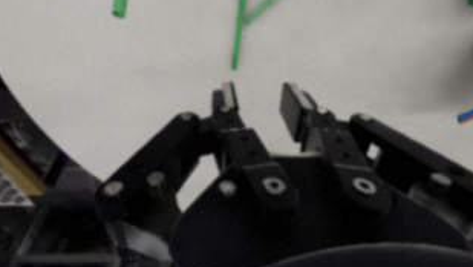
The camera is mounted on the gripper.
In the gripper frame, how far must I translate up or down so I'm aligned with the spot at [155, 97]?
Approximately 12.9cm down.
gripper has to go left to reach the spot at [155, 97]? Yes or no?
Yes.
